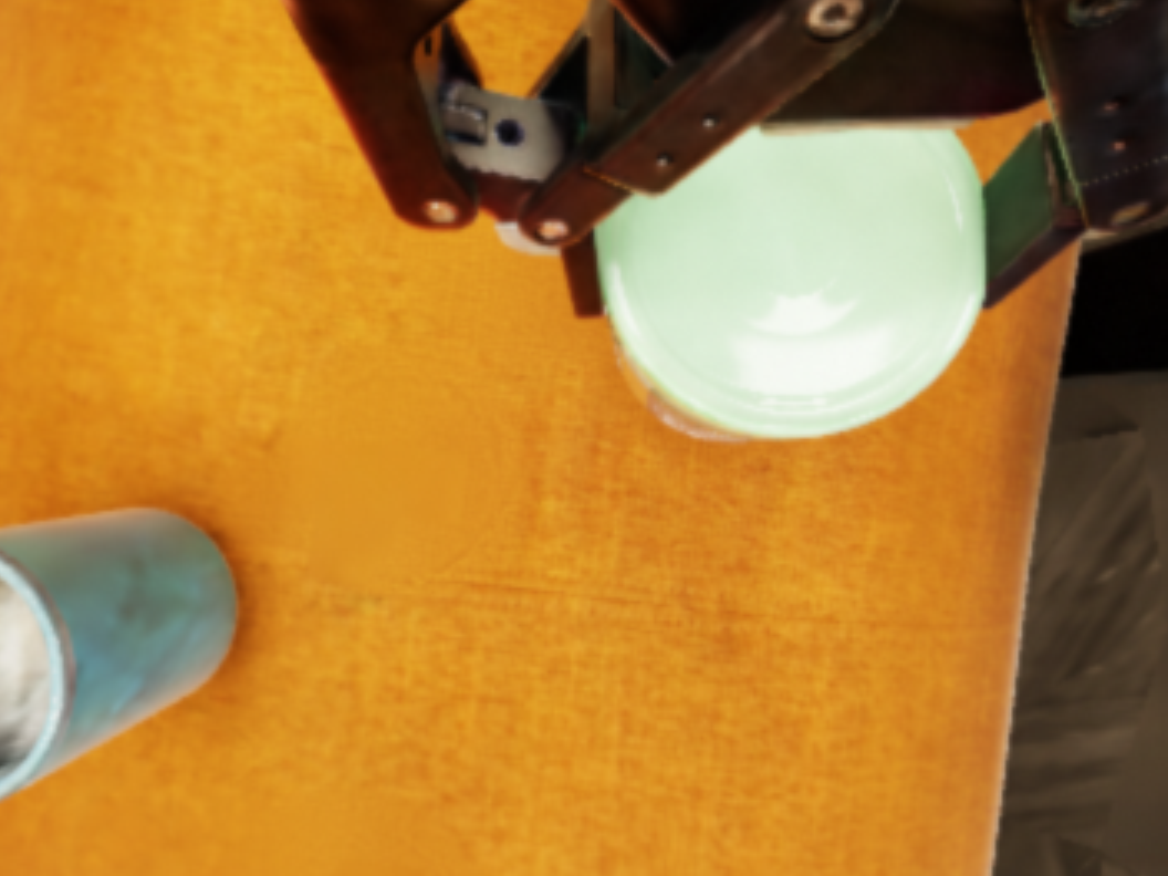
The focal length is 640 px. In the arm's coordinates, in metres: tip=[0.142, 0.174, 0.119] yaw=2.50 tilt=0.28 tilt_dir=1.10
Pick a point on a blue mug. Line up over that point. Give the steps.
Blue mug: pixel (11, 675)
Spot straight below the gripper: (715, 333)
Gap right in the image ~ -0.267 m
Gap up in the image ~ -0.125 m
Image right, in the arm's axes = (cos(yaw), sin(yaw)) = (cos(2.50), sin(2.50)) = (-0.801, 0.598)
Image up, in the arm's axes = (-sin(yaw), cos(yaw)) = (-0.598, -0.801)
Move = gap right * image right + gap up * image up = -0.267 * (-0.801, 0.598) + (-0.125) * (-0.598, -0.801) = (0.289, -0.060) m
Target = tip + move = (0.142, 0.174) + (0.289, -0.060) = (0.431, 0.114) m
Length of the move = sqrt(0.289**2 + (-0.060)**2) = 0.295 m
Already lined up (within 0.02 m)? 0.295 >= 0.02, so no
